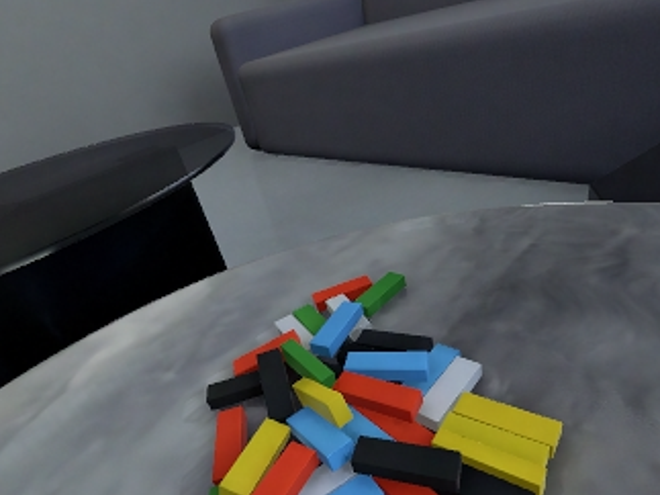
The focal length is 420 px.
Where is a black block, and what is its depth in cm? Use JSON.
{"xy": [479, 493], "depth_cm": 19.2}
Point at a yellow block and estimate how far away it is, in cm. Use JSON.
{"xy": [513, 420], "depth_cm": 21.9}
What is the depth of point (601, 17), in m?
0.878
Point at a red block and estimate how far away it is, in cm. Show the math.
Position in the image: (352, 387)
Opposite edges: (335, 382), (420, 408)
Apparent size = √((420 − 335)² + (408 − 382)²) = 89 px
Real size ≈ 5.2 cm
Distance from the camera = focal length × real size ÷ apparent size = 420 × 5.2 ÷ 89 = 24.5 cm
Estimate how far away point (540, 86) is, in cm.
103.0
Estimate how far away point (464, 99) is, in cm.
119.1
